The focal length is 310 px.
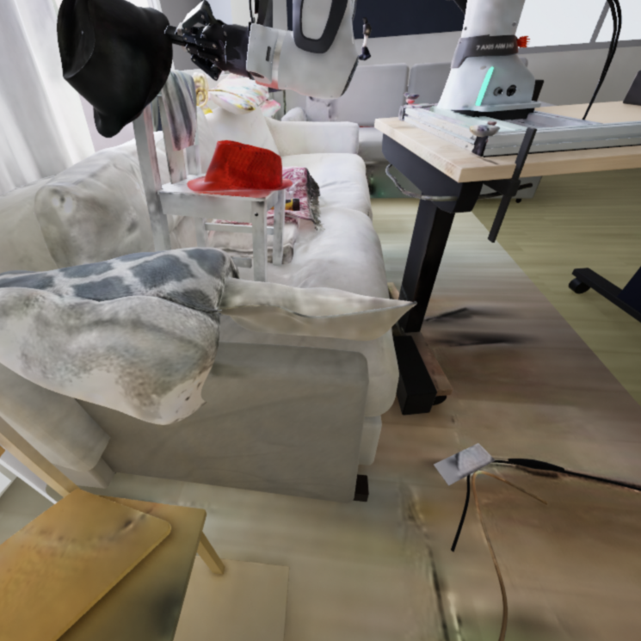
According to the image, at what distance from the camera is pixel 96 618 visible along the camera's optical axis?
0.47 meters

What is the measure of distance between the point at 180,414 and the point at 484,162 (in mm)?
706

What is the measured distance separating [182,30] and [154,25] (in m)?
0.06

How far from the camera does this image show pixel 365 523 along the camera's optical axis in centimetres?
89.5

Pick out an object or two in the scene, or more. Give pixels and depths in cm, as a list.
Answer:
- black hat (106, 27): 42.6 cm
- red hat (225, 165): 65.5 cm
- patterned throw pillow (119, 332): 36.7 cm
- wooden chair (65, 617): 44.3 cm
- beige cushion (372, 323): 45.9 cm

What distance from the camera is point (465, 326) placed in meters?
1.49

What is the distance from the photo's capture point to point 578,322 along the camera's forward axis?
1523mm

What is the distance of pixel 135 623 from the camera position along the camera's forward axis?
0.47 metres

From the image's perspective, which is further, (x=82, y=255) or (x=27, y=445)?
(x=82, y=255)

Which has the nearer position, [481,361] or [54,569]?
[54,569]

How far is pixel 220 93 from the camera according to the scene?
52.08 inches

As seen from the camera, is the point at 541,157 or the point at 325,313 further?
the point at 541,157

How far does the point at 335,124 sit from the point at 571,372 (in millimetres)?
1821

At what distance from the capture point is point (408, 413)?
113.6 cm

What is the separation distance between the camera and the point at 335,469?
75.9 cm

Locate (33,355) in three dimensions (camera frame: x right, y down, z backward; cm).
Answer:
(-37.0, 4.4, -36.6)

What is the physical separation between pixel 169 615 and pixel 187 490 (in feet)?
1.57

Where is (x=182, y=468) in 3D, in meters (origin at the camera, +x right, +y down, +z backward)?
(-0.373, 0.386, -0.824)
